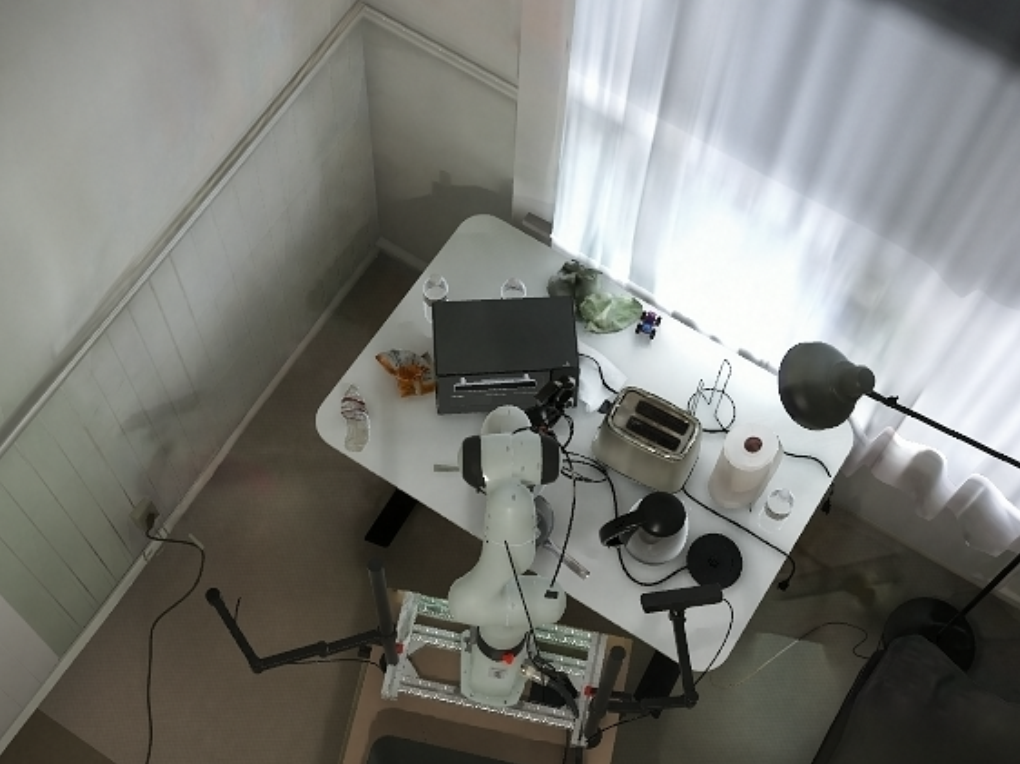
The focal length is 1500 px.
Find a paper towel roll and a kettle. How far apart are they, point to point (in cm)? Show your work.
Paper towel roll: pixel (746, 481), depth ≈ 356.7 cm
Kettle: pixel (663, 514), depth ≈ 352.8 cm
Gap in the image plane ≈ 21.6 cm
Depth gap = 356.7 - 352.8 = 3.9 cm
Total distance = sqrt(gap in the image plane^2 + depth gap^2) = sqrt(21.6^2 + 3.9^2) = 21.9 cm
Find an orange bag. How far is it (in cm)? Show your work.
Location: (407, 365)
Edges: (403, 350), (409, 395)
Size in pixels = sqrt((409 - 403)^2 + (395 - 350)^2) = 45 px
True size ≈ 12.0 cm
Distance from the camera = focal length * true size / size in pixels = 1500 * 12.0 / 45 = 400.0 cm
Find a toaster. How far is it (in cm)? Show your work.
Location: (657, 443)
Edges: (604, 417), (694, 463)
Size in pixels = sqrt((694 - 604)^2 + (463 - 417)^2) = 101 px
True size ≈ 24.9 cm
Distance from the camera = focal length * true size / size in pixels = 1500 * 24.9 / 101 = 369.8 cm
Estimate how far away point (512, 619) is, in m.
3.227
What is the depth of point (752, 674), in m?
4.344
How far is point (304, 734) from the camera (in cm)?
424.9
